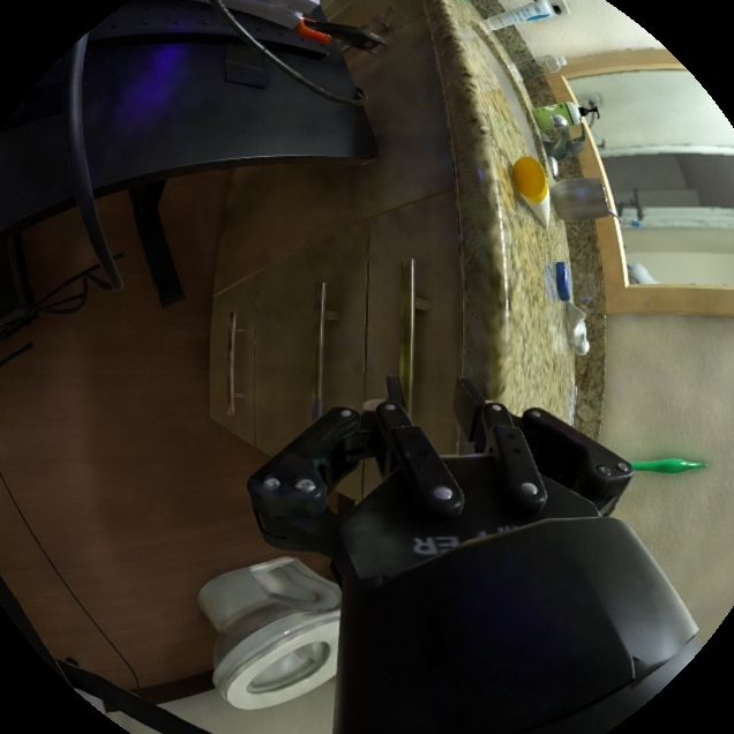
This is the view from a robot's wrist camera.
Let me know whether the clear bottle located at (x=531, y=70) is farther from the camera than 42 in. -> no
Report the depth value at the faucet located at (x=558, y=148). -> about 19.2 in
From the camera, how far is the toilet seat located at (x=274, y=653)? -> about 18.6 in
